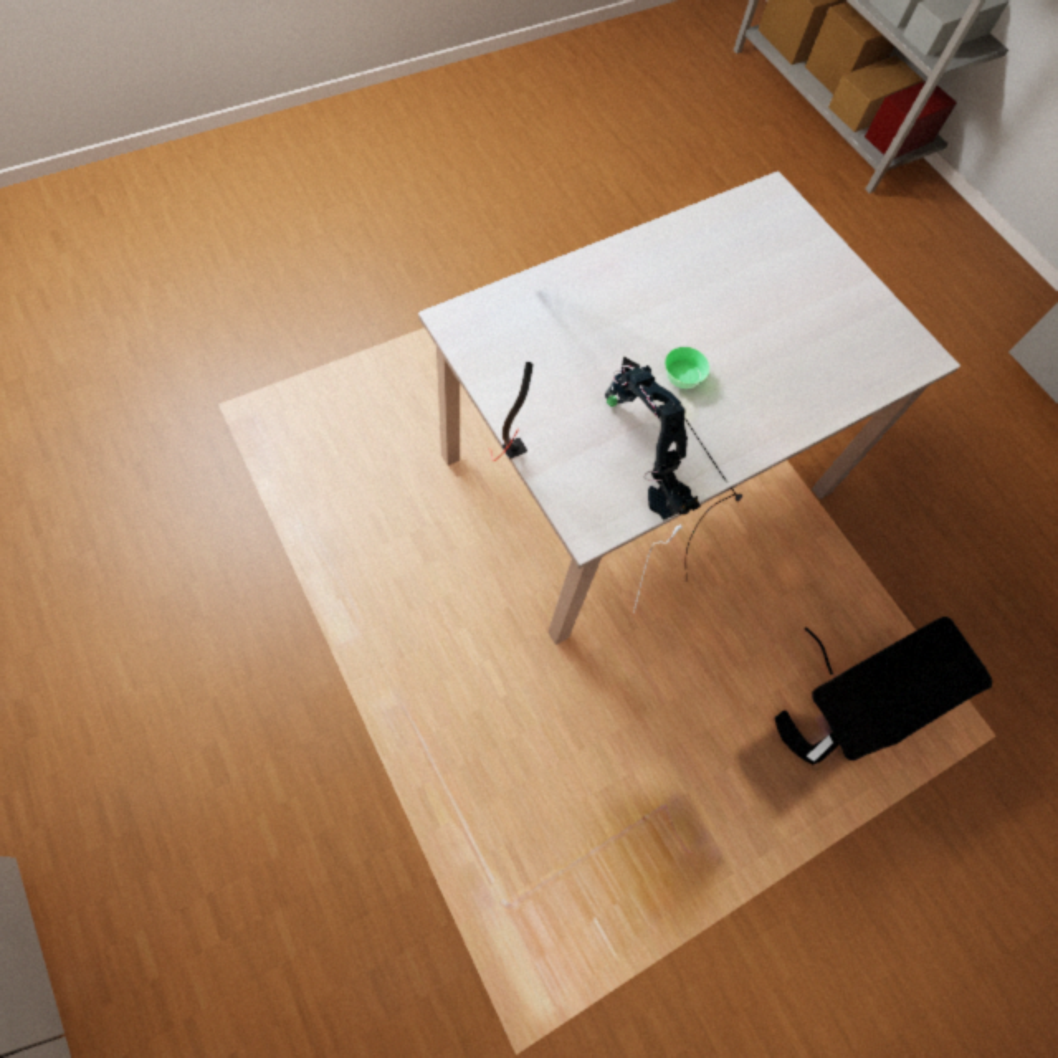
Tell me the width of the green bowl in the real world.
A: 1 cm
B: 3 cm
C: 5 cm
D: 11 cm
D

